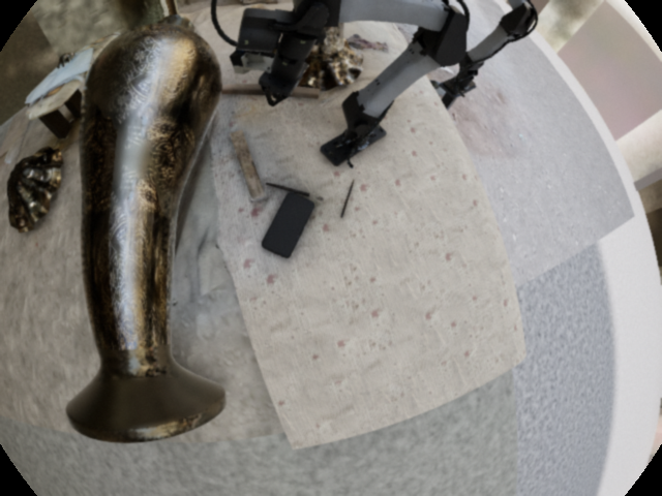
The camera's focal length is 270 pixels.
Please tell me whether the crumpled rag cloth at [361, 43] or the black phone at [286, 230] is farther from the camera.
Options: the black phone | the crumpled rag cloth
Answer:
the crumpled rag cloth
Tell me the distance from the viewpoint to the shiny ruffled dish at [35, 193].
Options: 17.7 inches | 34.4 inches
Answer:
17.7 inches
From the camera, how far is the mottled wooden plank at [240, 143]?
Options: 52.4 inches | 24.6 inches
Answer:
24.6 inches
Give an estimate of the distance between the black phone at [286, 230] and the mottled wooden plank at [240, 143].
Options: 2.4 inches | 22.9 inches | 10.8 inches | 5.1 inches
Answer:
10.8 inches
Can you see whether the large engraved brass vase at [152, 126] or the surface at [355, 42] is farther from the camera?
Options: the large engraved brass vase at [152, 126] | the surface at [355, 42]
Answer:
the surface at [355, 42]
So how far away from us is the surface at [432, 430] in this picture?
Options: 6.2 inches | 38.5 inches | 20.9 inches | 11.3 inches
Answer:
20.9 inches
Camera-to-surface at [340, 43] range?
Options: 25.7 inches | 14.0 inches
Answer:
25.7 inches
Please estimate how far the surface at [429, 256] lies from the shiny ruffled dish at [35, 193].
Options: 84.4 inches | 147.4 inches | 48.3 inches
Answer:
48.3 inches
